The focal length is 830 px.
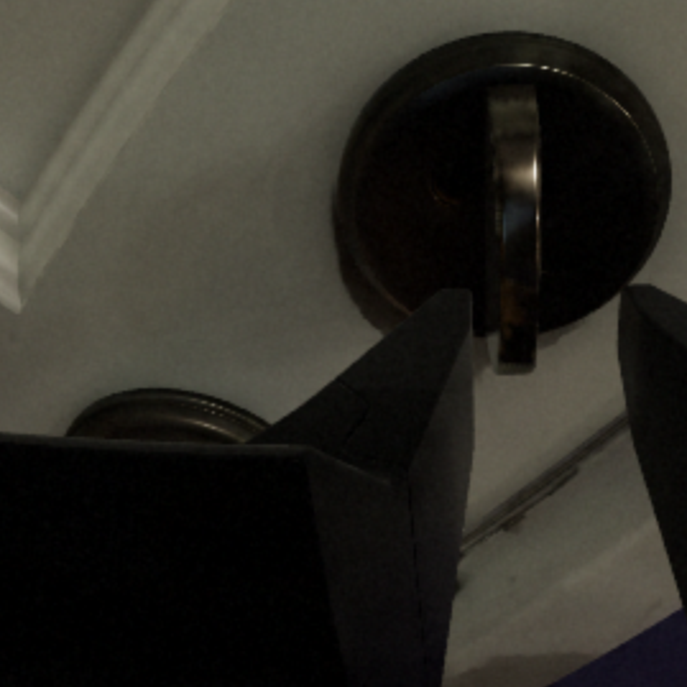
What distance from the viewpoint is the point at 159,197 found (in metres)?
0.16

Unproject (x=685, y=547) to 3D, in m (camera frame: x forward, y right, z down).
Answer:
(0.082, 0.036, 0.023)

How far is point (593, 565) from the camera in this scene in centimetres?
18.5

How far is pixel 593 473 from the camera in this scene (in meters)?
0.19

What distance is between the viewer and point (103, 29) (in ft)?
0.51

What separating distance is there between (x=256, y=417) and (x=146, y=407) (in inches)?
0.99

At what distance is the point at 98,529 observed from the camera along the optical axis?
42 millimetres

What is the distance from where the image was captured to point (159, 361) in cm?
18.4

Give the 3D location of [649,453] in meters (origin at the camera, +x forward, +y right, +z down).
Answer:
(0.092, 0.036, 0.014)

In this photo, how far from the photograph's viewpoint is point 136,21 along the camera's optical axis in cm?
15.2

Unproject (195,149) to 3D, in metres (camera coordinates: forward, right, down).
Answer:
(0.152, -0.029, -0.036)

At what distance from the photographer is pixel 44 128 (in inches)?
6.68

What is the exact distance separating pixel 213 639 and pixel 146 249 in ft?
0.43

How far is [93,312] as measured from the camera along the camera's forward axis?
0.583ft

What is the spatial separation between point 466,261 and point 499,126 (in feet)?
0.12
